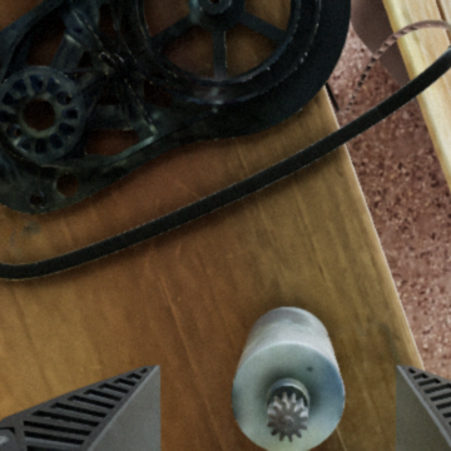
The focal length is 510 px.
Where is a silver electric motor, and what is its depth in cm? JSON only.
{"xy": [292, 416], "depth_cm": 14.0}
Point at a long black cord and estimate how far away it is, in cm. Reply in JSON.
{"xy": [273, 173], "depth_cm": 21.2}
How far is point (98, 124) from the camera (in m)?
0.213
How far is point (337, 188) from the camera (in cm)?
21.8
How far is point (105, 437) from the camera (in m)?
0.107
